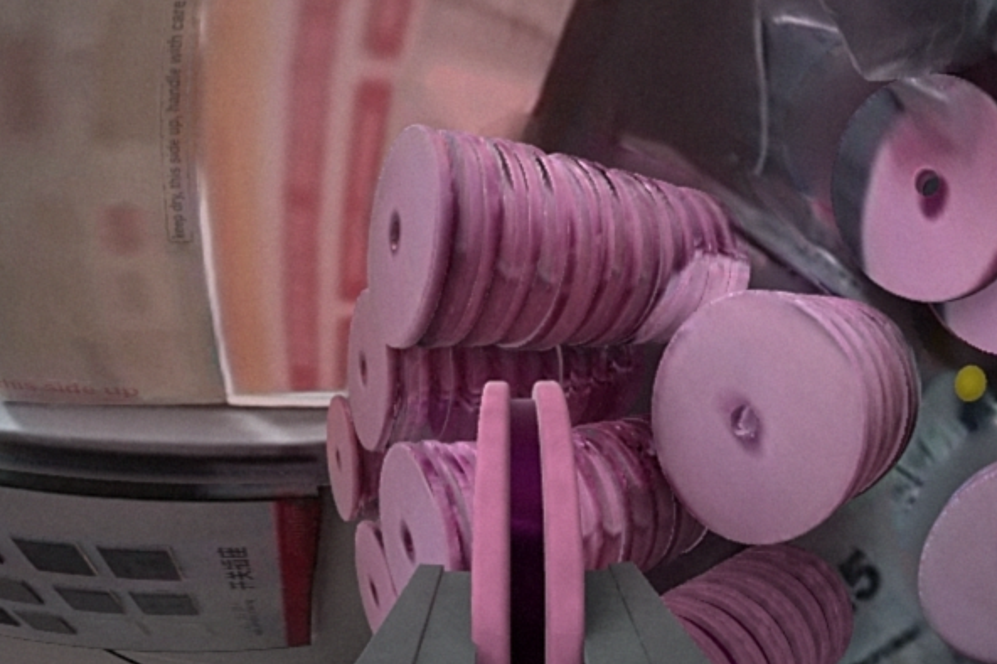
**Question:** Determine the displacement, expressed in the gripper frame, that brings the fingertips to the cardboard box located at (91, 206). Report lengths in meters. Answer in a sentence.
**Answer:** Move 0.322 meters left, 0.140 meters up and 0.193 meters forward.

